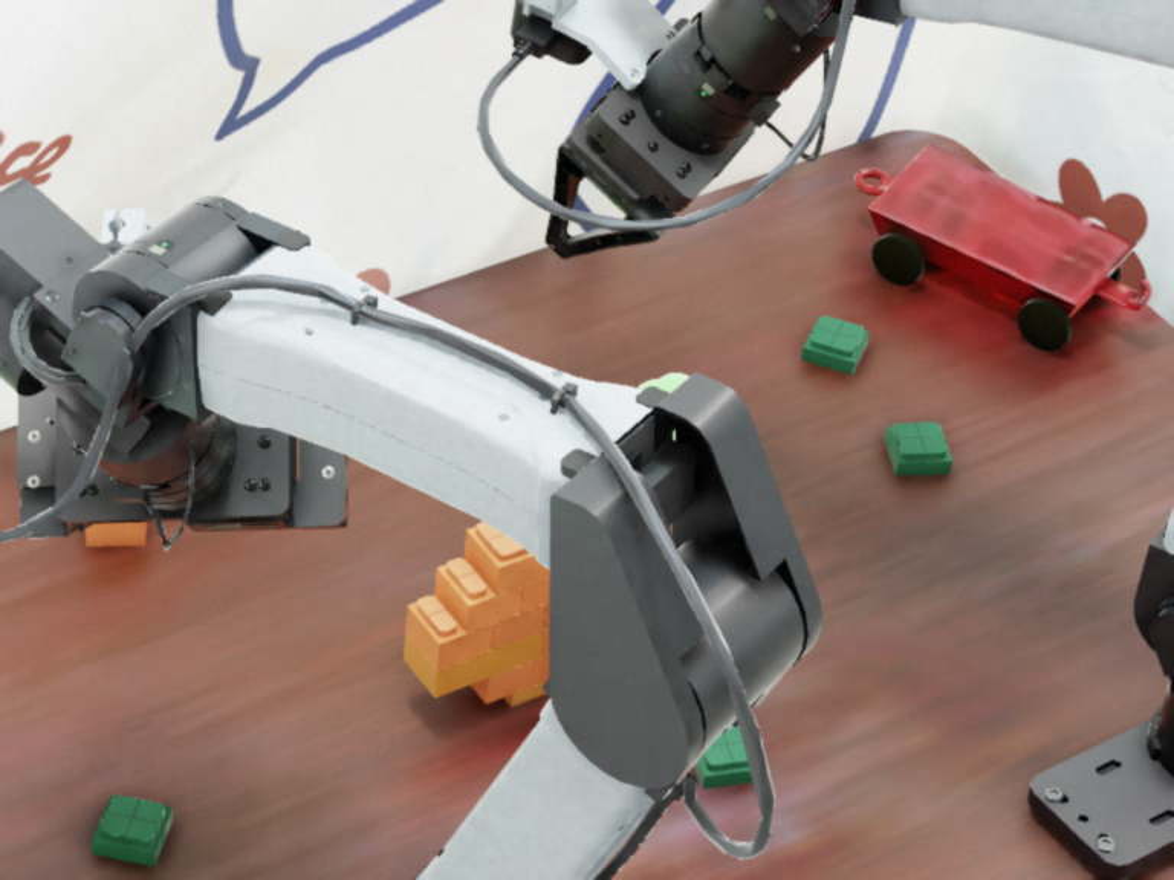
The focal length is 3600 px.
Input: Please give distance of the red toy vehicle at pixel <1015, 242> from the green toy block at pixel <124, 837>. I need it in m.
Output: Estimated: 0.68 m.
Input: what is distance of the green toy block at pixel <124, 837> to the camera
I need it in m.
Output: The depth is 1.73 m.
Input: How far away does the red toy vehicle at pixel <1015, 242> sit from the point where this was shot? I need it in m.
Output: Close to 2.10 m.
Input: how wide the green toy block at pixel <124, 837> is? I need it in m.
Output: Best guess: 0.03 m.
